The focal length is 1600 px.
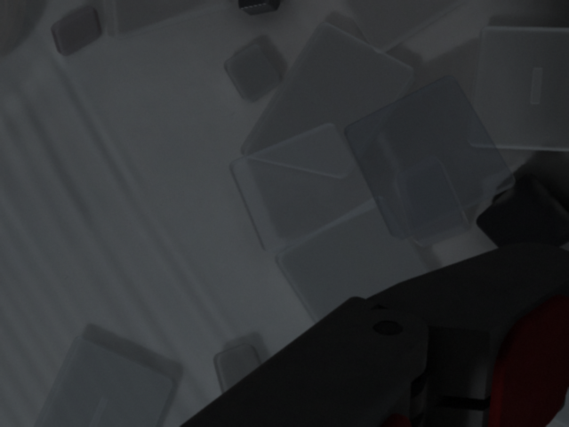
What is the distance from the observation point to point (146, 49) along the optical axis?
1.528 ft

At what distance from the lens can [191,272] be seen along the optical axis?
1.472 feet

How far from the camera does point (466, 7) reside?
17.32 inches

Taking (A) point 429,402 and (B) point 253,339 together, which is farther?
(B) point 253,339

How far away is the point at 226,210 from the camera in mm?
449

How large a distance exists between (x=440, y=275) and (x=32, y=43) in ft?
0.613

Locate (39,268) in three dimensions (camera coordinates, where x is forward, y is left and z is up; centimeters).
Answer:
(46.2, 7.1, -1.6)

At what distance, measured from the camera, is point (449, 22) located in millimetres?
441

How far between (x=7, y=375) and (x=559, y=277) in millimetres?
186

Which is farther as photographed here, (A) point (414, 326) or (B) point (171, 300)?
(B) point (171, 300)

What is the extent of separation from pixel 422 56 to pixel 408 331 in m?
0.145

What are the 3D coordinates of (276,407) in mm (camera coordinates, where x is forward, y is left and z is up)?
(285, 2, -35)

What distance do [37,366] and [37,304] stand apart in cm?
1.8

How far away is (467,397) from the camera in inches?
12.73

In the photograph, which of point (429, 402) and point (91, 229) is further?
point (91, 229)

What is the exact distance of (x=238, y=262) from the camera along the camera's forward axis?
445mm

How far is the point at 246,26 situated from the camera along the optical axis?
45.8 cm
